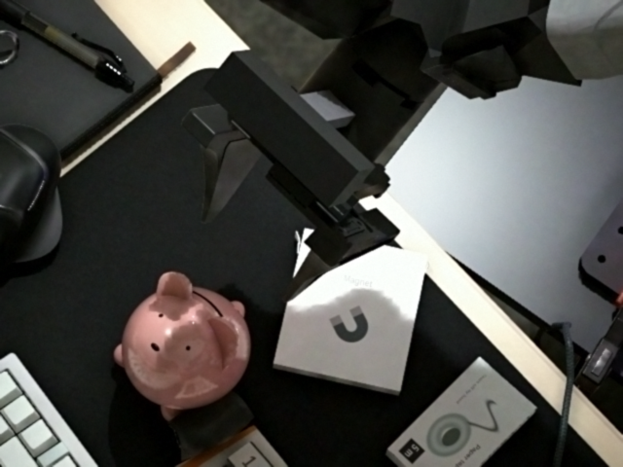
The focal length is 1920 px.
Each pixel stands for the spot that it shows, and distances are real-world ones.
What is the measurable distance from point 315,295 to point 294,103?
0.288 metres

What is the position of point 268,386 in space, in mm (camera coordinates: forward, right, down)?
(1228, -28, 98)

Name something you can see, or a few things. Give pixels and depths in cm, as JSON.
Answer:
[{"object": "pink piggy bank", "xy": [156, 352], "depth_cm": 112.6}, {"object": "black pen", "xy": [20, 17], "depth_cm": 127.7}, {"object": "braided cord", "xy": [558, 455], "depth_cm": 121.7}, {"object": "paper tape box", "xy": [453, 429], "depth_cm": 120.8}]

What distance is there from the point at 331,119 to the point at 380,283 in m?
0.269

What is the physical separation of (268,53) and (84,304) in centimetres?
92.8

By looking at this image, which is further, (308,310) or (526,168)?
(526,168)

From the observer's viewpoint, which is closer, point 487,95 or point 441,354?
point 487,95

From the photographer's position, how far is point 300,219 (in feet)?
4.153

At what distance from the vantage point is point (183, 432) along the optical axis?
46.89 inches

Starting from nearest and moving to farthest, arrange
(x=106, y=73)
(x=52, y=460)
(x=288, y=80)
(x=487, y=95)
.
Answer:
1. (x=487, y=95)
2. (x=52, y=460)
3. (x=106, y=73)
4. (x=288, y=80)

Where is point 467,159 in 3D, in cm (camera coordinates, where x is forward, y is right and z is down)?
(132.3, 10.8, -5.1)

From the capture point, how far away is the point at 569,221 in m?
1.311

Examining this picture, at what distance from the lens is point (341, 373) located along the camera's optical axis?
1221mm

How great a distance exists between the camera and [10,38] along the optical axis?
1.283m

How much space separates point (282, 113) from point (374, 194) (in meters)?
0.130

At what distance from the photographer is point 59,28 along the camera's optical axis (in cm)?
128.8

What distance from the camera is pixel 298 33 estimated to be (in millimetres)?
2139

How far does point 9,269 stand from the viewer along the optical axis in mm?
1245
